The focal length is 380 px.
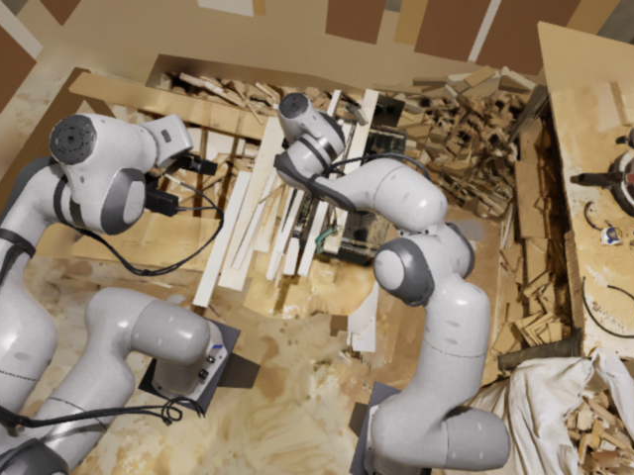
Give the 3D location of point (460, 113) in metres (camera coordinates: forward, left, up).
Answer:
(2.112, -0.800, 0.695)

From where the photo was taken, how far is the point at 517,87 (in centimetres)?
204.2

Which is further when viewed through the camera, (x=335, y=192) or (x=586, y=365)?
(x=586, y=365)

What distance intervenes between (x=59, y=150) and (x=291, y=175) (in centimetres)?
44.6

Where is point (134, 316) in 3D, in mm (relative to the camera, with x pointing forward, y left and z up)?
(745, 350, -151)

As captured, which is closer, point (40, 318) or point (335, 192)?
point (40, 318)

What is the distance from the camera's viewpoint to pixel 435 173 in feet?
7.117

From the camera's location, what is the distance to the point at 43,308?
537 mm

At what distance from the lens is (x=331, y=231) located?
1.153m

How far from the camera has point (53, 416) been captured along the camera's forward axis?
1.960 feet

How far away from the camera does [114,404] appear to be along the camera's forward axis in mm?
654

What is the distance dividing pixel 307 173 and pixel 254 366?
1.187m

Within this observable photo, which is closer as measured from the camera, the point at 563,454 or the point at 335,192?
the point at 335,192

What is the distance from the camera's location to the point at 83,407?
0.617m

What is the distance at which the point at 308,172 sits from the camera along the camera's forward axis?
33.26 inches

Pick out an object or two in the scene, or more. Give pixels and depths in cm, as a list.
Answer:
- stained off-white board (267, 228): 148.4 cm
- wide white strip (217, 263): 142.2 cm

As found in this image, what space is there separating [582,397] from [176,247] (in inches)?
60.78

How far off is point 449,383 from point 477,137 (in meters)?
1.916
